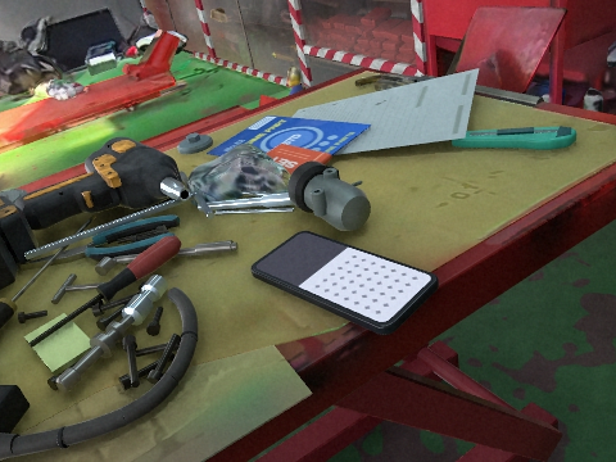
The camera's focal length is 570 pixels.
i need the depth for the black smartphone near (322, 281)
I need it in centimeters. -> 49.1
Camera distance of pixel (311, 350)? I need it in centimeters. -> 43.7
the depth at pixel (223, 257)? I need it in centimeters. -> 57.4
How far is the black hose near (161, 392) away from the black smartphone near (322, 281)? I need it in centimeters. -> 16.1
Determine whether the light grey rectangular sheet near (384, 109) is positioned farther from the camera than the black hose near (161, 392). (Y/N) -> Y.
